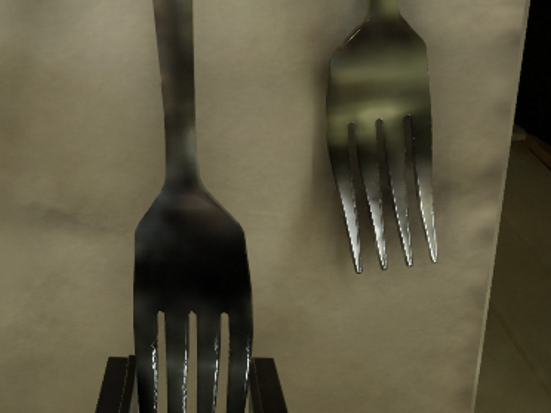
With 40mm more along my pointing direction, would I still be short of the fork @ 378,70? Nope
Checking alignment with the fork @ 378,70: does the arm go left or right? Right
